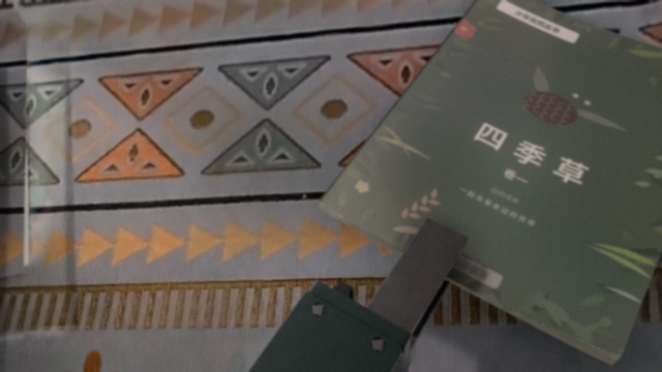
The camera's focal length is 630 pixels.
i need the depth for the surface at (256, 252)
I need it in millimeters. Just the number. 431
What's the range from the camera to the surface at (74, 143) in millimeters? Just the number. 494
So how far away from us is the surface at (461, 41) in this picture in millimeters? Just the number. 426
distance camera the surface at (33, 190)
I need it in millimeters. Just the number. 485
